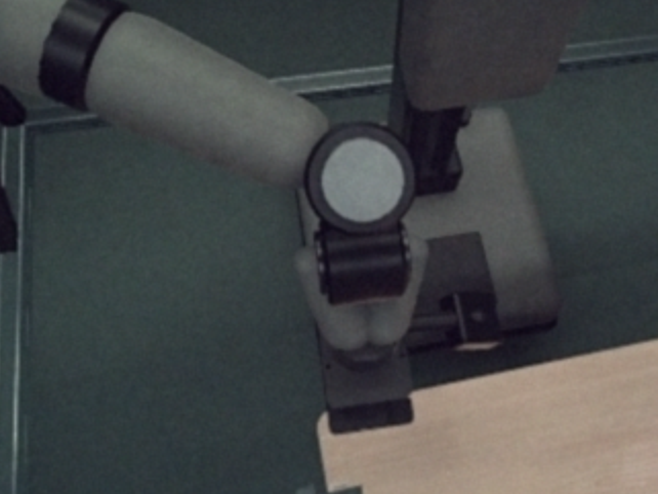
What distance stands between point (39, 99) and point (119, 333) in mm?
642

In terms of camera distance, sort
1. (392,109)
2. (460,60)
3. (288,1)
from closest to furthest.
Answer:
(460,60) → (392,109) → (288,1)

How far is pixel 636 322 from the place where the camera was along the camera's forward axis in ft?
4.375

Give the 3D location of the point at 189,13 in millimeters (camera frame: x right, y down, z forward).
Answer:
(-362, -615, 1666)

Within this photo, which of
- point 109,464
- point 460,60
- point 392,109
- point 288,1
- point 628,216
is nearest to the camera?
point 460,60

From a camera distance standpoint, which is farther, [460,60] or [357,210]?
[460,60]

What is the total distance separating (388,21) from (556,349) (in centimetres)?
93.7

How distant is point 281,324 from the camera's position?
53.84 inches

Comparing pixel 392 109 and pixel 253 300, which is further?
pixel 253 300

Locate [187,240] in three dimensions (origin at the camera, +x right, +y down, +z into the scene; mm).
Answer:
(-316, -15, 1444)

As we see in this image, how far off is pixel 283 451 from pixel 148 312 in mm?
418

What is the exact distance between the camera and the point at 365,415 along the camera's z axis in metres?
0.486

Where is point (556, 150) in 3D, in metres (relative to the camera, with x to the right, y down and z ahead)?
(0.557, -0.236, 1.487)

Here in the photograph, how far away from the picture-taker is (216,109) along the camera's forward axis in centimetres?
33.0

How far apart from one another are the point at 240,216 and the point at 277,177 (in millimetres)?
1125

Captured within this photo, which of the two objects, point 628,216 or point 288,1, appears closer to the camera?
point 628,216

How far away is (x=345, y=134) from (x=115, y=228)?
1.226 metres

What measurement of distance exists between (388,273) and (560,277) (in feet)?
3.648

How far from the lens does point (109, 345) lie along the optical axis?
4.489 feet

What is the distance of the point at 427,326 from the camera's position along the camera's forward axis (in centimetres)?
46.7

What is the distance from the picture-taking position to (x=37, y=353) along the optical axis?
4.491 ft

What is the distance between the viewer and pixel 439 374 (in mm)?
1315

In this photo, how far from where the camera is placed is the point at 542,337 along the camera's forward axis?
4.370 feet
